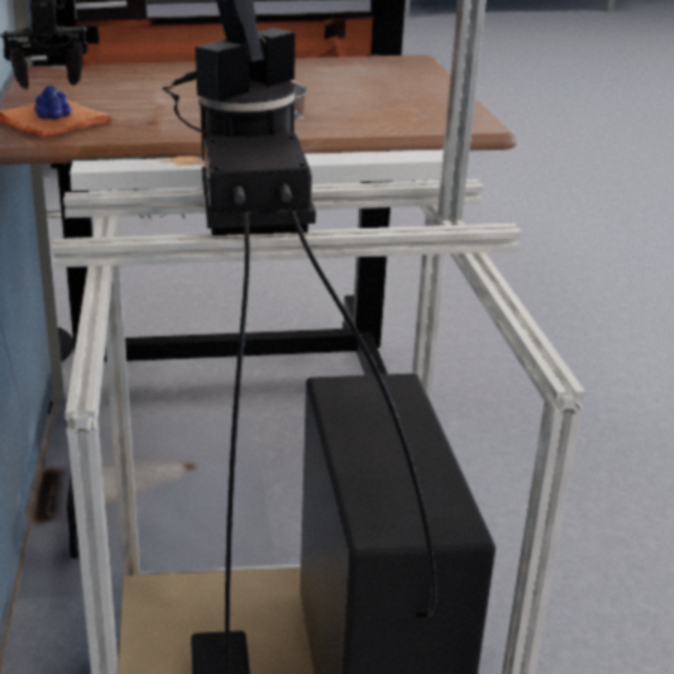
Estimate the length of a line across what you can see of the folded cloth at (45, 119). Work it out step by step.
True size ≈ 13.2 cm
Opposite edges: (3, 123), (109, 114)
Size in pixels = sqrt((109 - 3)^2 + (123 - 114)^2) = 106 px
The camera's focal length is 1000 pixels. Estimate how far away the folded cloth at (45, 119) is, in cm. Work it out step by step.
Depth = focal length * true size / size in pixels = 1000 * 13.2 / 106 = 124.5 cm
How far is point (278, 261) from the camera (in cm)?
237.2
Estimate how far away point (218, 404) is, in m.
1.83
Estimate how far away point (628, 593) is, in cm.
139.0
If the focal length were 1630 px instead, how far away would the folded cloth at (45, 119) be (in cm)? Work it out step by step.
Depth = focal length * true size / size in pixels = 1630 * 13.2 / 106 = 203.0 cm
